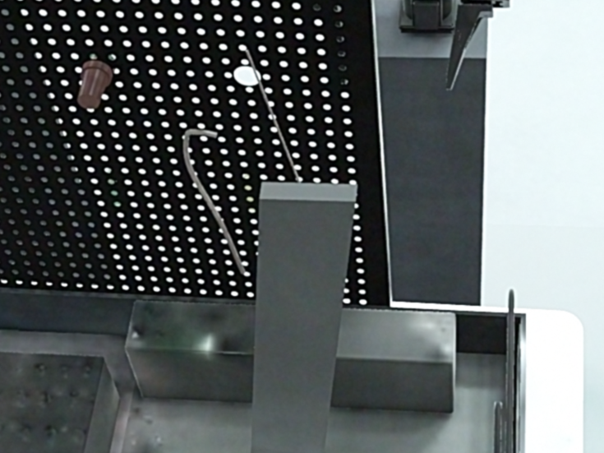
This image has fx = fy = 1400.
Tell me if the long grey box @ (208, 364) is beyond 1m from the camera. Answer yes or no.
Yes
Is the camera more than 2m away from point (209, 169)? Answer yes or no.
No
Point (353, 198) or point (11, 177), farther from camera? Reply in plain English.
Point (11, 177) is deeper.
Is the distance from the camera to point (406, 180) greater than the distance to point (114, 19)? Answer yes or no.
Yes
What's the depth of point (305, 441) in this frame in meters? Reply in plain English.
Roughly 1.01m from the viewpoint.
